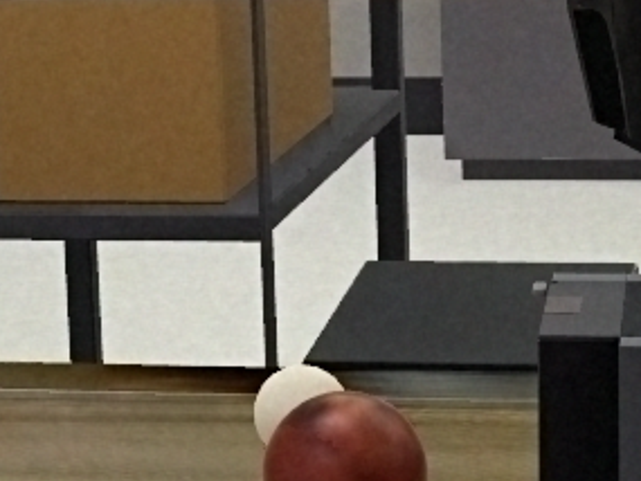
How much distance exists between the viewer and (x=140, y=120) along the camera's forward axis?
221.6cm

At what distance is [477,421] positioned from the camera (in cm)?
86.7

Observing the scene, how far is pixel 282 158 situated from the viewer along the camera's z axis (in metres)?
2.39

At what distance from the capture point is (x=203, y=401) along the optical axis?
898 mm

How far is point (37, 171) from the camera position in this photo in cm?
224.0

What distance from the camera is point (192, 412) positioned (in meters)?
0.89

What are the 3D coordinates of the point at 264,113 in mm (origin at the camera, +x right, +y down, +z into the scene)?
(-38, -87, 2180)

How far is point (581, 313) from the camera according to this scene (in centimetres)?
32.1

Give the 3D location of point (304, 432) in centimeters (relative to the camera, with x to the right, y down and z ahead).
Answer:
(-0.3, 3.6, 60.3)

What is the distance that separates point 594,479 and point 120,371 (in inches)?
24.71

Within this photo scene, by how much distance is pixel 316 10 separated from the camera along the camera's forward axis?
250.0 centimetres

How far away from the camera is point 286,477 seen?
0.60 meters

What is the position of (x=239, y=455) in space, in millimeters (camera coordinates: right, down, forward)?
(-21, 57, 842)
